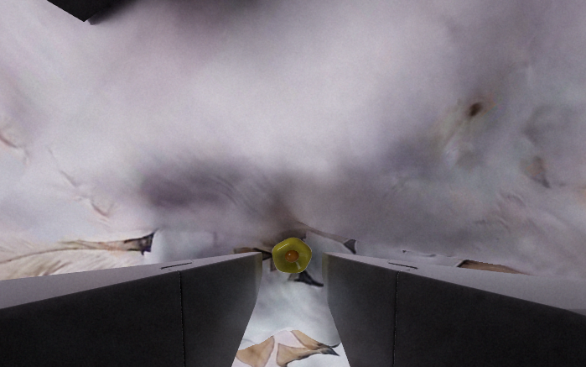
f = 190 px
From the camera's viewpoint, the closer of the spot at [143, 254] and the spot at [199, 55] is the spot at [199, 55].
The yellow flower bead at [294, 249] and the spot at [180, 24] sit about 10 cm from each other.
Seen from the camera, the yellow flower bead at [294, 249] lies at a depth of 9 cm.
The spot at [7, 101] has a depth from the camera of 7 cm.
